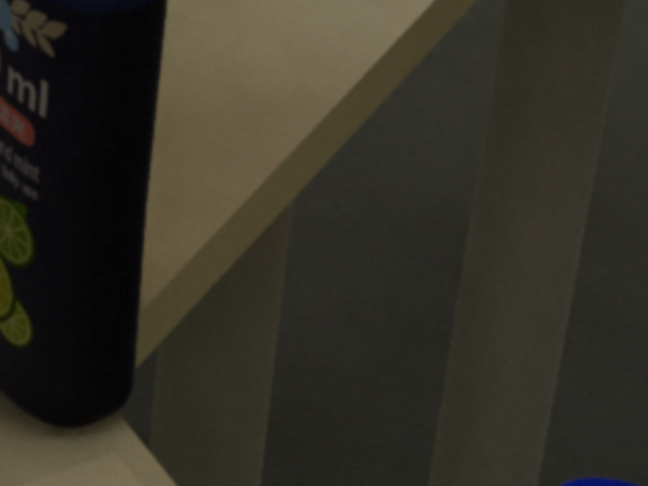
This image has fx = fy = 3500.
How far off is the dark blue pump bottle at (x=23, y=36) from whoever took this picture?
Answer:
101.3 centimeters
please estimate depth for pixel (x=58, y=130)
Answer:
102.3 centimeters
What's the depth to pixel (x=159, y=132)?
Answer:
121.9 centimeters
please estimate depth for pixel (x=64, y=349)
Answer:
107.5 centimeters
